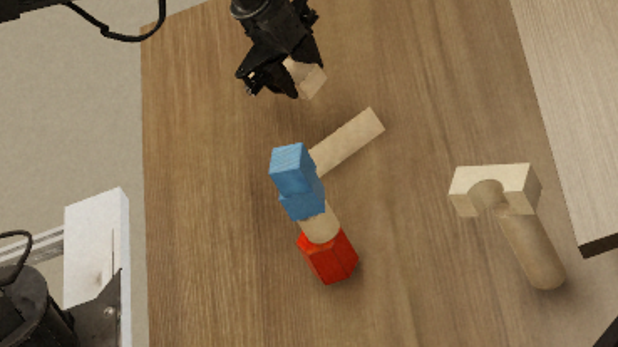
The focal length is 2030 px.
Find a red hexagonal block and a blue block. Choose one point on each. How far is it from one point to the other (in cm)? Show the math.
Red hexagonal block: at (339, 255), depth ≈ 171.0 cm
Blue block: at (297, 212), depth ≈ 169.1 cm
Gap in the image plane ≈ 5.3 cm
Depth gap = 171.0 - 169.1 = 1.9 cm
Straight-line distance = √(gap in the image plane² + depth gap²) = √(5.3² + 1.9²) = 5.6 cm
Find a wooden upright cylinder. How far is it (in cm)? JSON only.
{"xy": [538, 252], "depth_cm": 158.7}
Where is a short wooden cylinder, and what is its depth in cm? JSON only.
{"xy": [329, 228], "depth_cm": 170.2}
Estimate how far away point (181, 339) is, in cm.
176.3
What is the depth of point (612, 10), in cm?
161.4
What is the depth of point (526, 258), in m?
1.59
